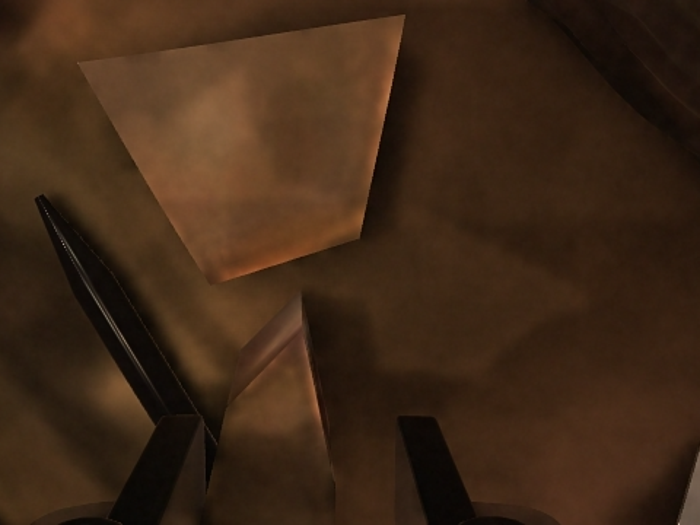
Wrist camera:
How far away from the viewer does the dark pen @ (155, 372) sit? Report lengths in inches.
=> I'd say 5.7 in.
Figure out the depth difference between pixel (636, 150) and the closer pixel (359, 121)
Report lengths in inches.
=> About 1.1 in.
How far does pixel (598, 505) lie from the point of view of this shot? Report lengths in inches.
=> 6.5 in or so.
Pixel (452, 309) — depth? Report lengths in inches.
=> Roughly 6.1 in from the viewpoint.
Pixel (499, 426) — depth? Report lengths in inches.
=> It's roughly 6.3 in from the lens.
